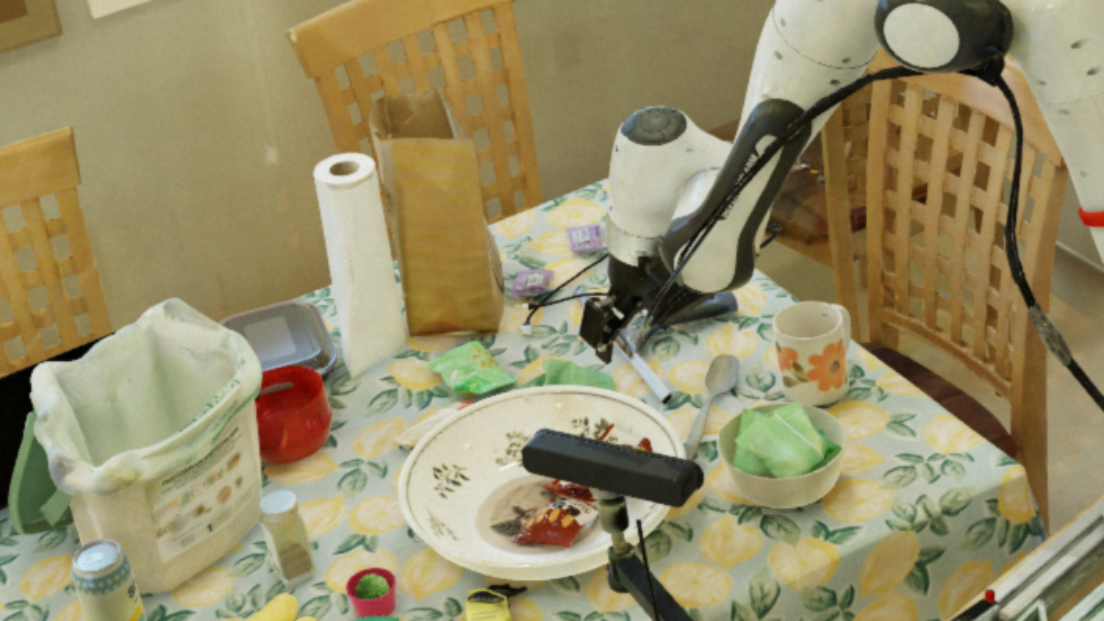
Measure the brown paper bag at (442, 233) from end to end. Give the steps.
Real size ≈ 33.6 cm
Endpoints: (417, 93), (462, 337)
Apparent size = sqrt((462 - 417)^2 + (337 - 93)^2) = 248 px
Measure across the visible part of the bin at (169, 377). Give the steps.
Real size ≈ 28.4 cm
Endpoints: (26, 419), (260, 465)
Apparent size = sqrt((260 - 26)^2 + (465 - 419)^2) = 238 px
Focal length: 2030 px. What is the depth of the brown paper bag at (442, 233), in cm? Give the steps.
Distance from the camera = focal length * real size / apparent size = 2030 * 33.6 / 248 = 275.0 cm
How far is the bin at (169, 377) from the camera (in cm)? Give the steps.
Distance from the camera = focal length * real size / apparent size = 2030 * 28.4 / 238 = 242.2 cm
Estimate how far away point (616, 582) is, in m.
1.918
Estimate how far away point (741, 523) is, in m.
2.293
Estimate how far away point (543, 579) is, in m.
2.234
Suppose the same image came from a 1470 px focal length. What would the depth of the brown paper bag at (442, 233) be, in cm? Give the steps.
Distance from the camera = focal length * real size / apparent size = 1470 * 33.6 / 248 = 199.2 cm
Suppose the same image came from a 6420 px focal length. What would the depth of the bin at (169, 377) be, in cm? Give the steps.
Distance from the camera = focal length * real size / apparent size = 6420 * 28.4 / 238 = 766.1 cm
